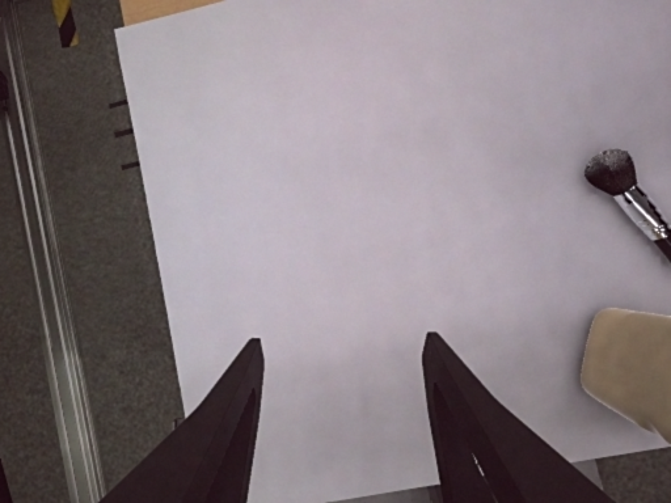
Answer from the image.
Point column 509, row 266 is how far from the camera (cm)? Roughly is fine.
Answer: 34 centimetres
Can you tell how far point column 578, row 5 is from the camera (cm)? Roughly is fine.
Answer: 34 centimetres
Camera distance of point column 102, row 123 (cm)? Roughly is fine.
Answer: 104 centimetres
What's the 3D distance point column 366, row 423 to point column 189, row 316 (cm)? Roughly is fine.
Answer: 20 centimetres
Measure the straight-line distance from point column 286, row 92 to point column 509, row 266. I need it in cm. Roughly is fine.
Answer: 27 centimetres
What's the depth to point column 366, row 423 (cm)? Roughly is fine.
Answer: 35 centimetres
